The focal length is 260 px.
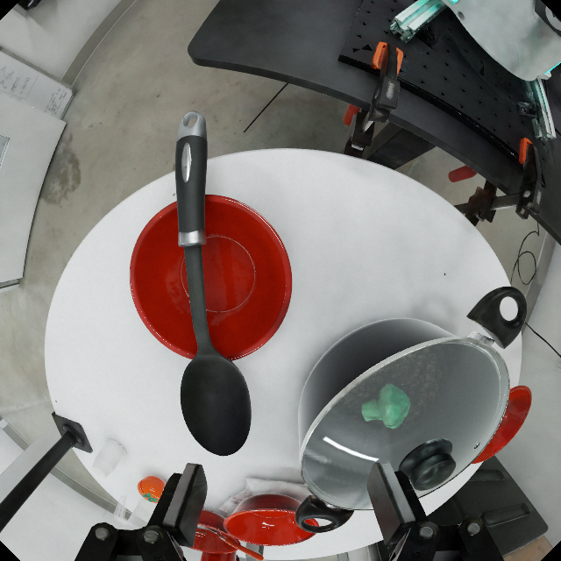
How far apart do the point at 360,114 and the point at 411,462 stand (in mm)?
352

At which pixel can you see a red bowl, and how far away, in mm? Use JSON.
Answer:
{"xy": [262, 524], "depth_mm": 351}

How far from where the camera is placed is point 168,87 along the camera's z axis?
88.2 cm

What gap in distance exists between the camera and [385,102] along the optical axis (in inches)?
6.39

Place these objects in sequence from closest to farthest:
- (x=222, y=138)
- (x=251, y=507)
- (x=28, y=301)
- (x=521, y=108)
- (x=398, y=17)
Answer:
(x=398, y=17)
(x=521, y=108)
(x=251, y=507)
(x=222, y=138)
(x=28, y=301)

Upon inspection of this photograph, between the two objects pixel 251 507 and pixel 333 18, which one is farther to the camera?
pixel 251 507

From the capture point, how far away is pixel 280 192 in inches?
10.90

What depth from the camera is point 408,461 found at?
18.1cm

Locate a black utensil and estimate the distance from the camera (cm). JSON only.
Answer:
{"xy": [212, 394], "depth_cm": 25.3}

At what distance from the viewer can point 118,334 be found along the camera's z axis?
305mm

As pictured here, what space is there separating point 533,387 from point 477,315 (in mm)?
1295

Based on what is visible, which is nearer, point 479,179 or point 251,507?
point 251,507

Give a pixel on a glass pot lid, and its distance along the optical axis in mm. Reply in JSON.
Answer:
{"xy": [446, 404], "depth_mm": 179}

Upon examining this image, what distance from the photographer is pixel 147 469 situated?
1.148ft

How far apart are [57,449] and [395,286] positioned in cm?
60.9

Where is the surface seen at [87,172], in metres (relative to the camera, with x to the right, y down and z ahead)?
(-0.913, -0.511, 0.938)

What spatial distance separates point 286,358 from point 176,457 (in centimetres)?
26.5

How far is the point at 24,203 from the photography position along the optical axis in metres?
0.855

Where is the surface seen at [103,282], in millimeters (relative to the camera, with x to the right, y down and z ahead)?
(-232, 3, 293)

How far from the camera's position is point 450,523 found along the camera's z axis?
384 millimetres
